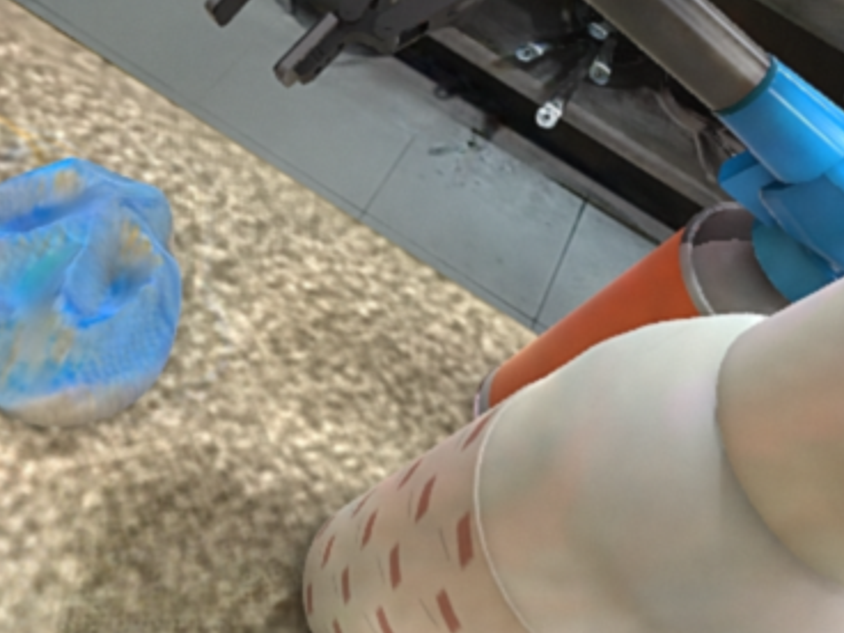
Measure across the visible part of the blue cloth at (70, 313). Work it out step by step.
True size ≈ 12.2 cm
Endpoints: (46, 165), (89, 421)
Apparent size = √((89 − 46)² + (421 − 165)²) = 260 px
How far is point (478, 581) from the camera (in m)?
0.185
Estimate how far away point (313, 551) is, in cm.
32.0
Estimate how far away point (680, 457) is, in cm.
13.6
